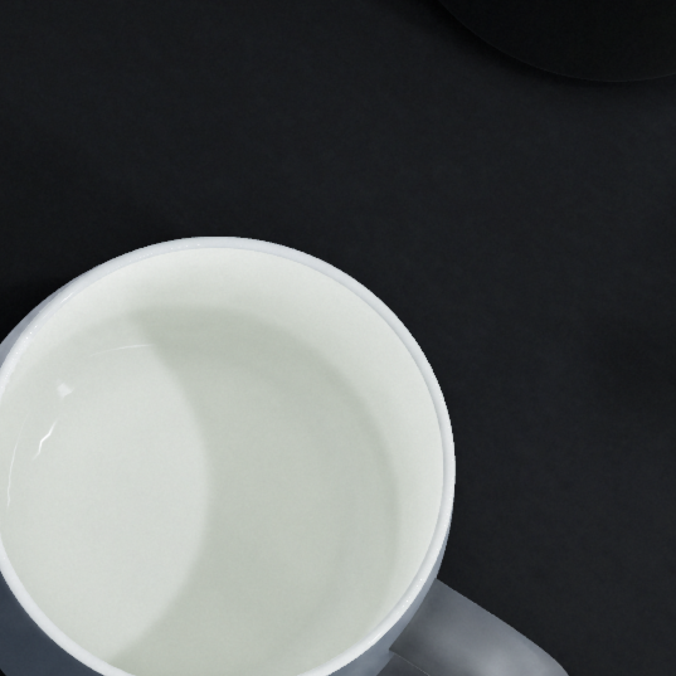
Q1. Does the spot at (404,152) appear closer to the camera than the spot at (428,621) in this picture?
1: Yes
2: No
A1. 2

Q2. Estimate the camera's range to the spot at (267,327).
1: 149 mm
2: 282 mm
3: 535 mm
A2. 3

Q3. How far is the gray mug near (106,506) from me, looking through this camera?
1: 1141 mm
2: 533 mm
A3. 2

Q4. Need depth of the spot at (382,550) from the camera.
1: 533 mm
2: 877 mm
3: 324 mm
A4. 1

